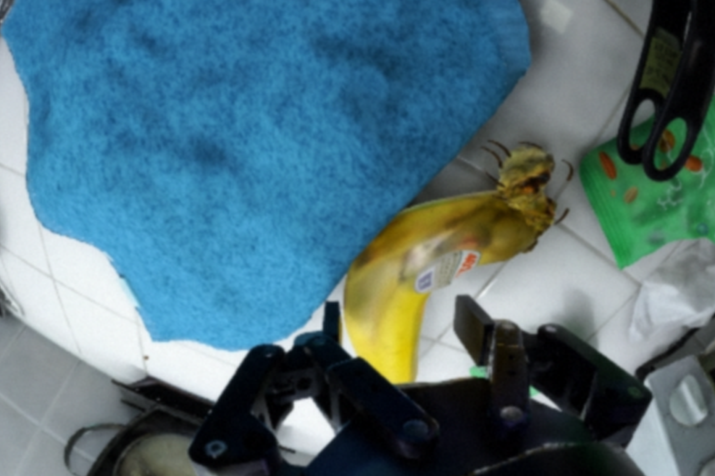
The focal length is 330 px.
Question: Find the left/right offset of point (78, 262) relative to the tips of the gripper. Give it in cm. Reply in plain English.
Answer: The lateral shift required before the jaws line up with point (78, 262) is 25.1 centimeters left.

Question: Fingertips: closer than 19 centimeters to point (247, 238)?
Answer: Yes

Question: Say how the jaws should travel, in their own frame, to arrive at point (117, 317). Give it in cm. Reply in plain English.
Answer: I can touch point (117, 317) with my fingertips by moving 23.6 centimeters left, 4.0 centimeters down and 7.7 centimeters forward.

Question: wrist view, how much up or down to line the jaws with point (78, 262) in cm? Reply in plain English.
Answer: In the wrist camera image, the vertical offset of point (78, 262) from the gripper's pointing line is 1.8 centimeters up.

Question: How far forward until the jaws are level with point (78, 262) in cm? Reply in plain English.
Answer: Ignoring sideways offset, point (78, 262) is ahead of the fingertips along the tool axis by 5.8 centimeters.

